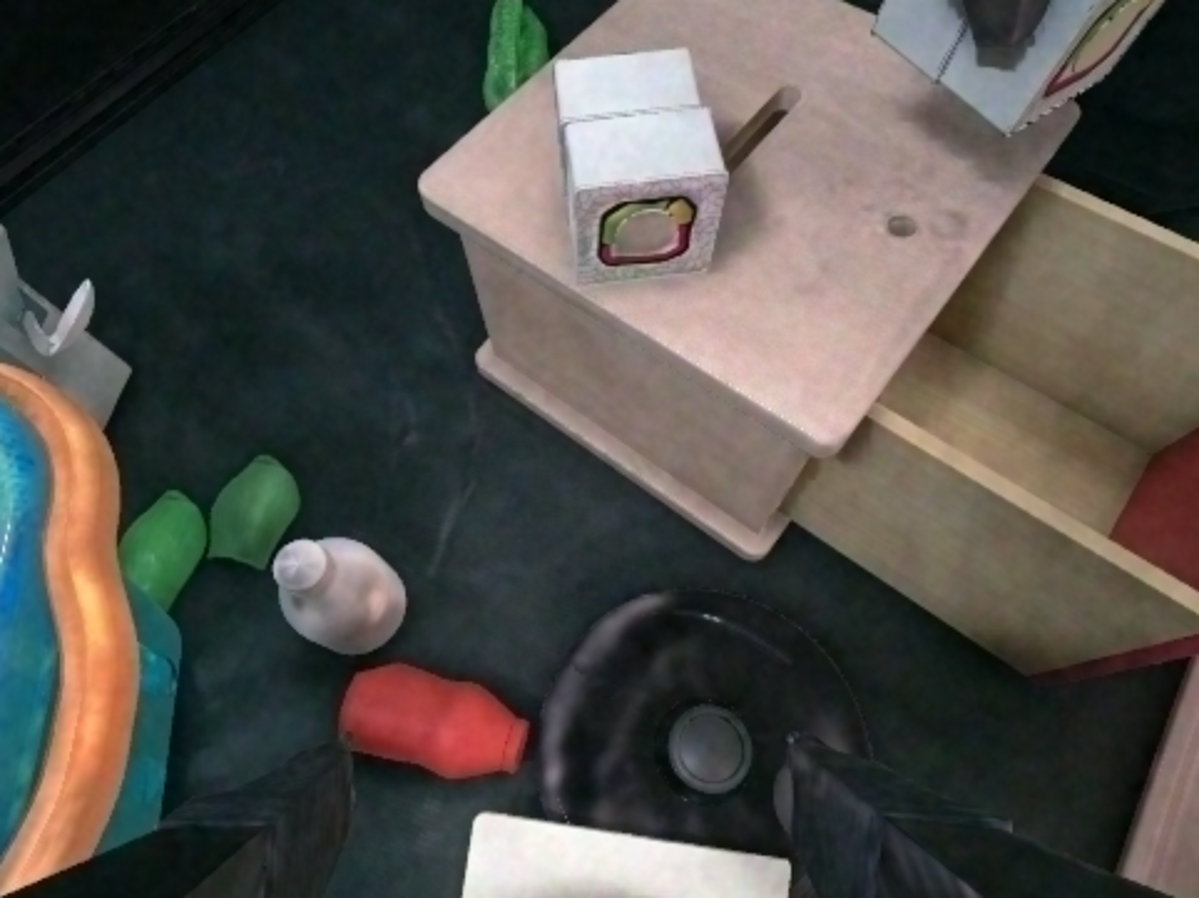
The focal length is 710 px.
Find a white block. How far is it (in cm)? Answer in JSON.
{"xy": [648, 170], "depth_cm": 16.6}
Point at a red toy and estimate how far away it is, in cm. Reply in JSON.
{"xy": [434, 717], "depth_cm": 23.3}
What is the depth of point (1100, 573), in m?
0.180
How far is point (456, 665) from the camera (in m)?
0.266
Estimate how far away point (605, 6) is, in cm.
41.4
